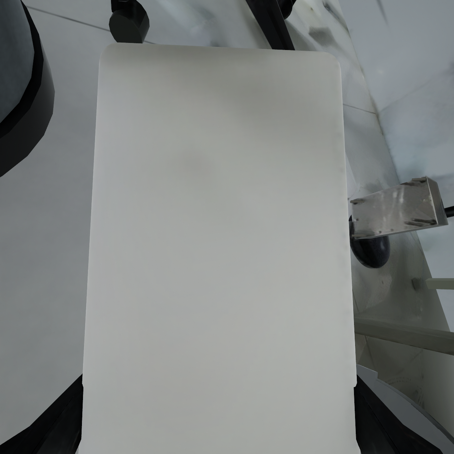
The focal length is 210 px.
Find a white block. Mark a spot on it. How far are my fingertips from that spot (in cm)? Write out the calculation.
Where the fingertips would meet: at (220, 336), depth ≈ 9.8 cm
White block: at (251, 321), depth ≈ 7.2 cm
Ahead = object depth - fingertip depth = 7.2 - 9.8 = -2.6 cm
Right of the fingertips ≈ 1.1 cm
Down from the fingertips ≈ -1.9 cm
Straight-line distance = √(ahead² + right² + down²) = √((-2.6)² + 1.1² + (-1.9)²) = 3.4 cm
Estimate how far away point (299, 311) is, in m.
0.073
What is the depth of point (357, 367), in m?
0.227
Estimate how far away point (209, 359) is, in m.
0.071
